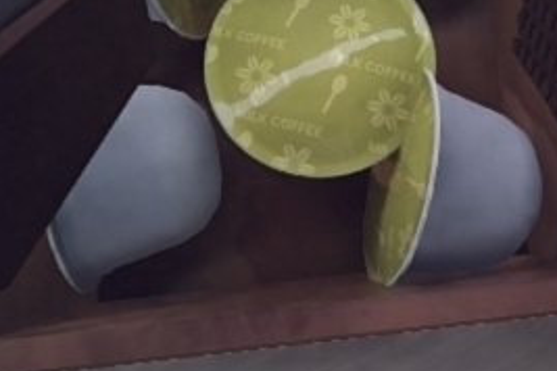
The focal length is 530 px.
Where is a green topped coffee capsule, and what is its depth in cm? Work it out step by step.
Pixel: (361, 44)
Endpoints: (219, 12), (408, 113)
Span in the image = √((408 - 219)² + (113 - 12)²) = 214 px
Real span ≈ 5.1 cm
Depth = focal length × real span / span in the image = 530 × 5.1 / 214 = 12.6 cm
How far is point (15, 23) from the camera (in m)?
0.059
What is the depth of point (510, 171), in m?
0.113
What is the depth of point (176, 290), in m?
0.145
